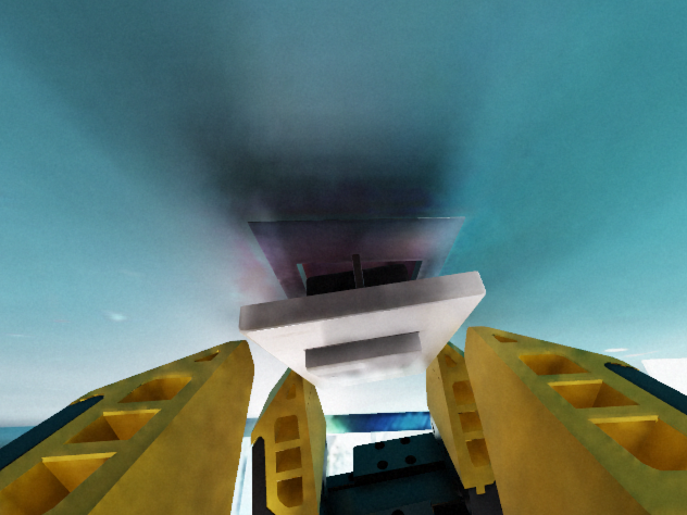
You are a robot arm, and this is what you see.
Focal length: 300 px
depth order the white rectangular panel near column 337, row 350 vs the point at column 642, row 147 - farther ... The white rectangular panel near column 337, row 350
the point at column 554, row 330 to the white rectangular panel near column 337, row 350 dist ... 0.161 m
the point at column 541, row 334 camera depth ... 0.184 m
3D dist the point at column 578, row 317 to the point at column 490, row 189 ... 0.136 m
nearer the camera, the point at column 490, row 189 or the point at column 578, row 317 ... The point at column 490, row 189
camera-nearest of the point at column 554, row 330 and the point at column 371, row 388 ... The point at column 554, row 330
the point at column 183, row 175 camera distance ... 0.069 m
